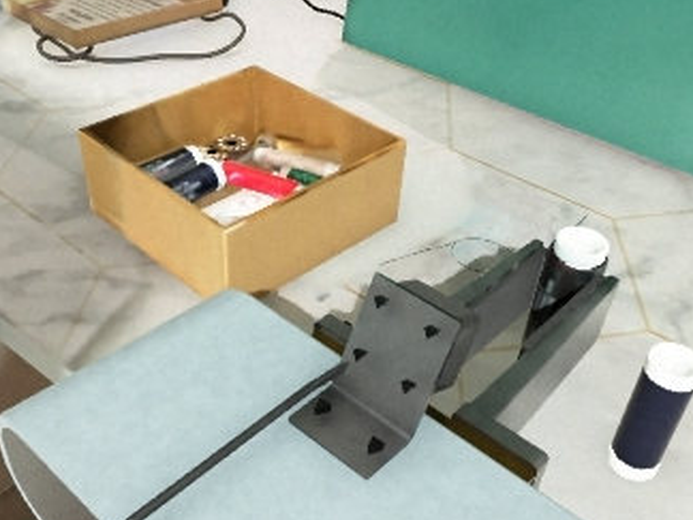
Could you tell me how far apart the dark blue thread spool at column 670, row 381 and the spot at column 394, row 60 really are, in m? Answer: Roughly 0.394m.
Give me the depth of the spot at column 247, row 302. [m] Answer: Roughly 0.244m.
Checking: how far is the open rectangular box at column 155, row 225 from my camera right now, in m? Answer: Roughly 0.387m.
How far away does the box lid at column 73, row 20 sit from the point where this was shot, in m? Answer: Roughly 0.622m.
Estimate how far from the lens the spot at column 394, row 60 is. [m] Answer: Roughly 0.615m.
